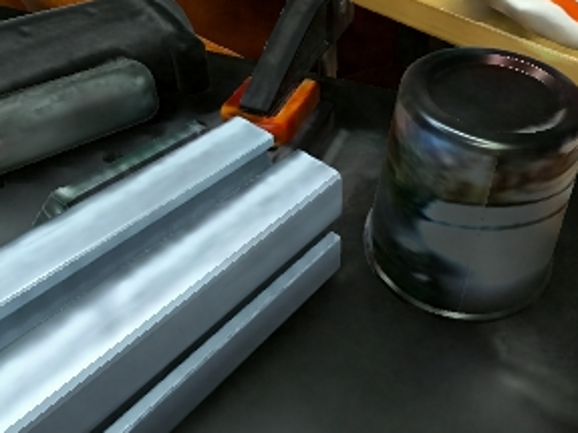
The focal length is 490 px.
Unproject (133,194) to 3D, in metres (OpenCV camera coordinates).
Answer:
(-0.033, -0.006, 0.122)

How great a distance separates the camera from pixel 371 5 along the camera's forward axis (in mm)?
454

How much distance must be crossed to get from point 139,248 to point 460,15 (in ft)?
1.19

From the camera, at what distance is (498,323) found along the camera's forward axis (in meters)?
0.15

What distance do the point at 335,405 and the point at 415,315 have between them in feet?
0.12

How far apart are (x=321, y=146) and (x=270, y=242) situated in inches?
4.21

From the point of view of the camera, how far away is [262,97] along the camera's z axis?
0.19 m

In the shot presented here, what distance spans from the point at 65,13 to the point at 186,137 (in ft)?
0.31

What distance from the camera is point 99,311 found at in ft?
0.33

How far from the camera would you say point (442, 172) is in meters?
0.12

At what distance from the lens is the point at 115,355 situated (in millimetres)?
96

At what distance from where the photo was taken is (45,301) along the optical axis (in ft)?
0.38

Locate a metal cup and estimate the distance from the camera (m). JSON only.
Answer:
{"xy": [450, 178], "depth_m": 0.120}

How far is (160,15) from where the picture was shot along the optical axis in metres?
0.19

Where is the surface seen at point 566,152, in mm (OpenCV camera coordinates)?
(69, -16, 110)

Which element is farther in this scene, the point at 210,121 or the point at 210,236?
the point at 210,121
